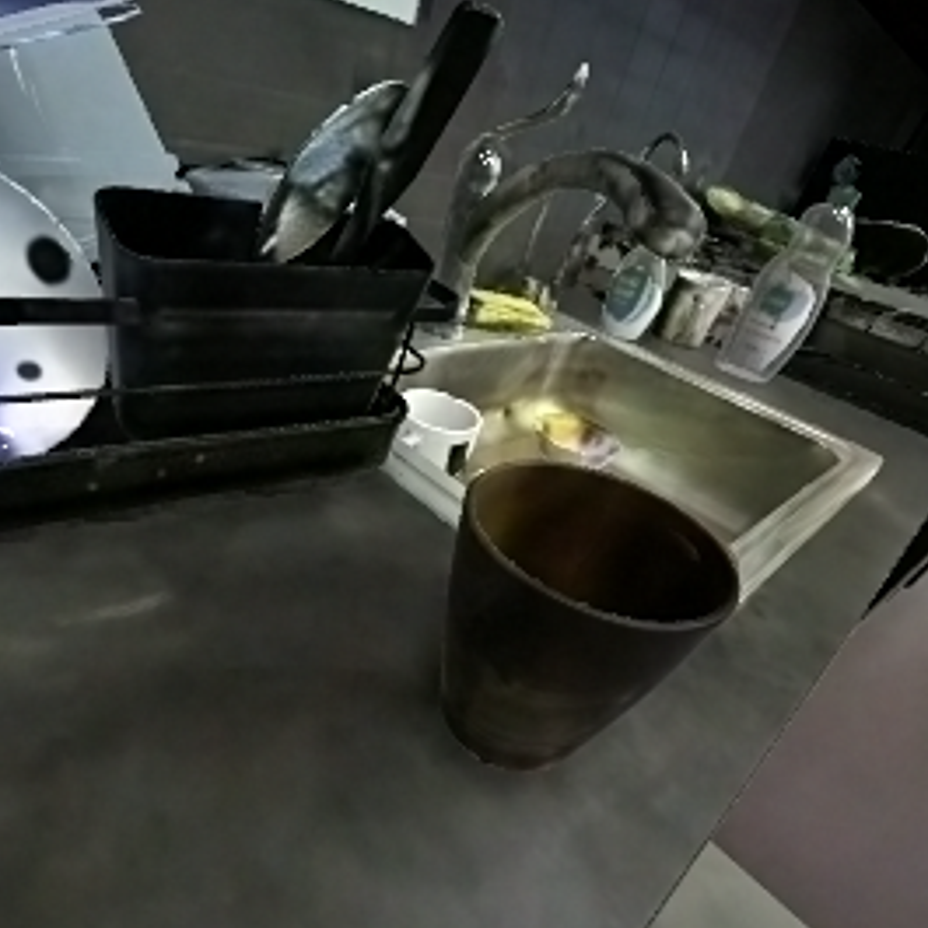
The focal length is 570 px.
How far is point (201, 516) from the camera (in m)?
0.336
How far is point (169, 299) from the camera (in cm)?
24.2
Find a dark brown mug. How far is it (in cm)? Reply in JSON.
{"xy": [558, 618], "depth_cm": 17.2}
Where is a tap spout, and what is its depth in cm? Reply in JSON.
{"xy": [674, 232], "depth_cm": 40.0}
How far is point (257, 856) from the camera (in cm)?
20.0
